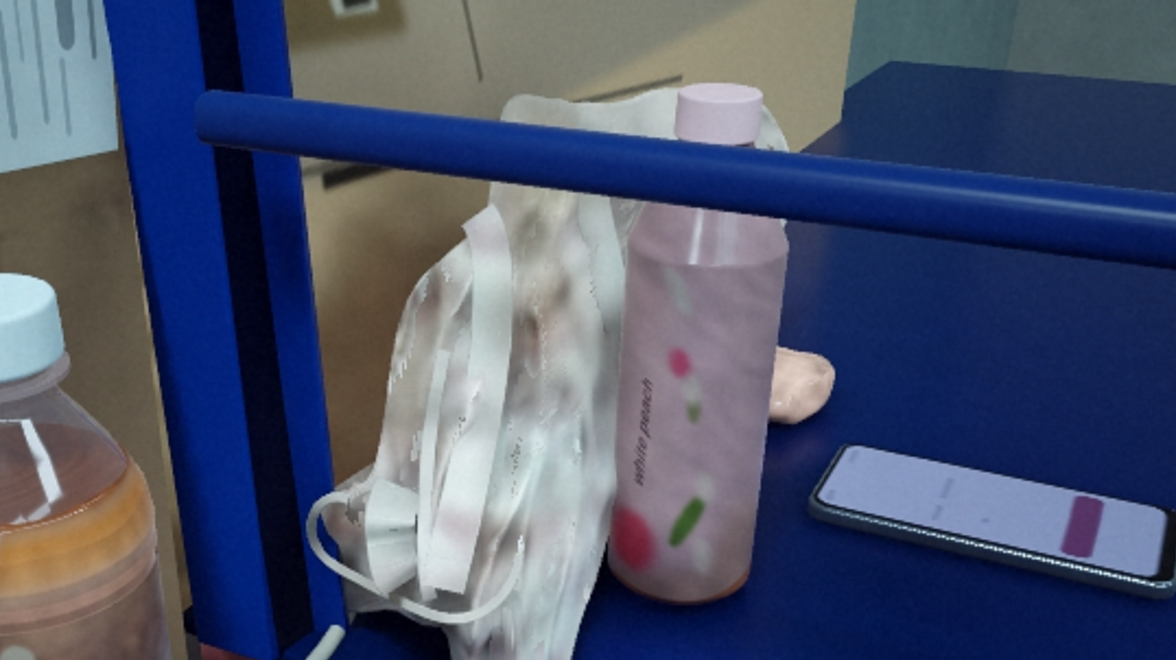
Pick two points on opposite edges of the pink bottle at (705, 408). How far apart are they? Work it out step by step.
Real size ≈ 6.0 cm
Opposite edges: (616, 398), (769, 416)
Size in the image = √((769 − 616)² + (416 − 398)²) = 154 px
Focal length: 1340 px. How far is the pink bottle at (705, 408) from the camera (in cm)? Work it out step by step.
Distance = focal length × real size ÷ size in the image = 1340 × 6.0 ÷ 154 = 52.2 cm
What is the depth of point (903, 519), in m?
0.601
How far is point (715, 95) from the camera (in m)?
0.477
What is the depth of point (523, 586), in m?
0.478
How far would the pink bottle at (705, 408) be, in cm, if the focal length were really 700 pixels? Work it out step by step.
Distance = focal length × real size ÷ size in the image = 700 × 6.0 ÷ 154 = 27.3 cm
